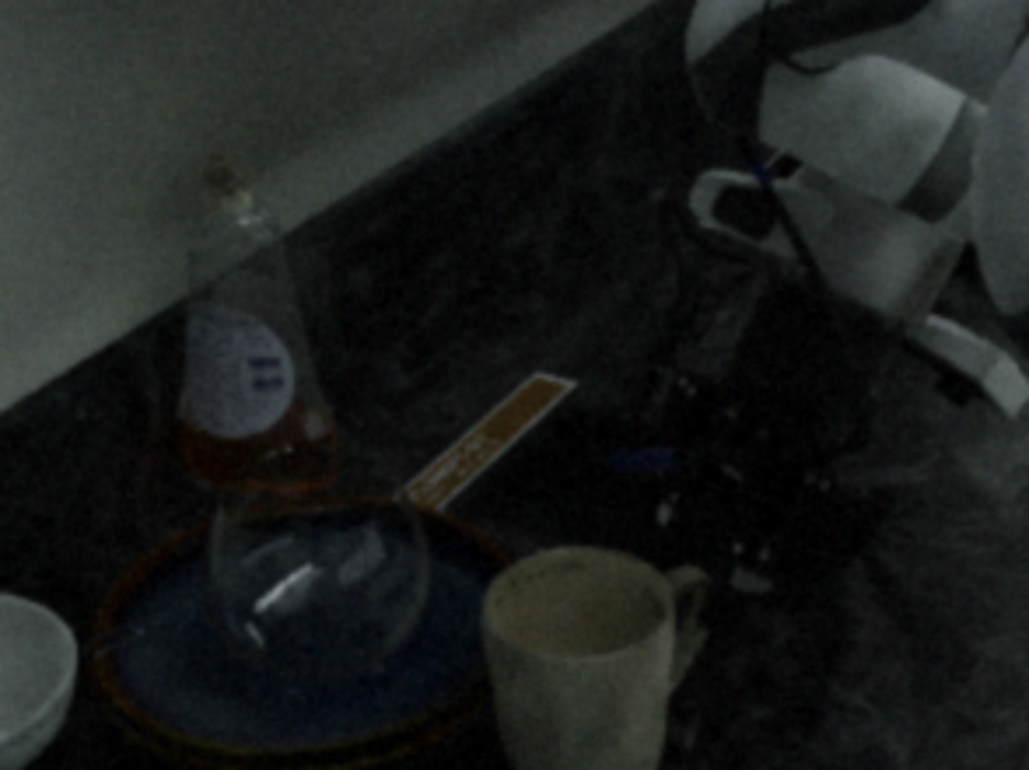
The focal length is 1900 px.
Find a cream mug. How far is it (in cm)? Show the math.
Location: (579, 621)
Endpoints: (490, 663), (667, 700)
Size in the image = sqrt((667 - 490)^2 + (700 - 663)^2) = 181 px
True size ≈ 9.1 cm
Depth = focal length * true size / size in the image = 1900 * 9.1 / 181 = 95.5 cm
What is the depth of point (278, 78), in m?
1.228
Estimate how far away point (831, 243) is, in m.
0.895
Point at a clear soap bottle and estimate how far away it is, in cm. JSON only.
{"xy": [264, 376], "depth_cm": 114.0}
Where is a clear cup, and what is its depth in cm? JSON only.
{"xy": [306, 551], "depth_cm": 93.0}
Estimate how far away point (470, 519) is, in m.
1.174
